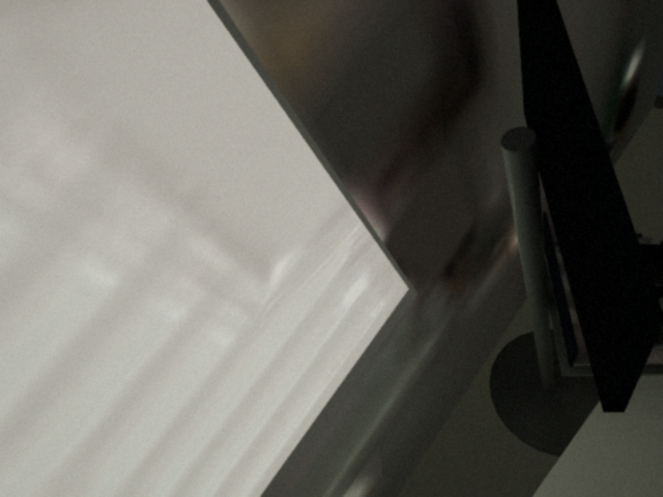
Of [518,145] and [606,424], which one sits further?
[606,424]

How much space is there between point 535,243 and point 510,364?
46.97 inches

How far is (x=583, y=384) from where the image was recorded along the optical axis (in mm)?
1573

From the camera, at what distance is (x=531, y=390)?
1.637 metres

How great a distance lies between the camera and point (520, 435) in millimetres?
1581

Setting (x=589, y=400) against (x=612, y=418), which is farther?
(x=589, y=400)

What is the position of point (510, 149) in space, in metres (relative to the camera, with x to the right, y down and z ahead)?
(0.227, -0.126, 0.528)

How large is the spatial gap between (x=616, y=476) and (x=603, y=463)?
3.0 centimetres

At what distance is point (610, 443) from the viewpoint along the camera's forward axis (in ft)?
2.924

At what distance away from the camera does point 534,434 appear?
1.564m

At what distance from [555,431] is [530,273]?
1074 millimetres

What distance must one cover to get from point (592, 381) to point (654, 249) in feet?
3.818

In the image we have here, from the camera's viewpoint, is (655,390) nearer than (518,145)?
No

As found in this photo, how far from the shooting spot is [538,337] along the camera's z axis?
1.092m

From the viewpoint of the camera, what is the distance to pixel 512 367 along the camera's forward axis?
1709 millimetres

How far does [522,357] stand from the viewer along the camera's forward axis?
5.607 feet

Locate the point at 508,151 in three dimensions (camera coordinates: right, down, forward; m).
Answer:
(0.226, -0.124, 0.530)

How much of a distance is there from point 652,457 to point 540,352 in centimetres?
37.5

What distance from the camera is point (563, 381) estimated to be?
1607mm

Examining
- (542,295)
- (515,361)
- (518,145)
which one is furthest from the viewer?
(515,361)

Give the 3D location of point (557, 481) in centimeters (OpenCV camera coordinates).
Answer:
(49.0, 50.6, 89.8)

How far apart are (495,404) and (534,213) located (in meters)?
1.289

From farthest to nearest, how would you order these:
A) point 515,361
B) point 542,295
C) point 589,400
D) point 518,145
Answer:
point 515,361
point 589,400
point 542,295
point 518,145
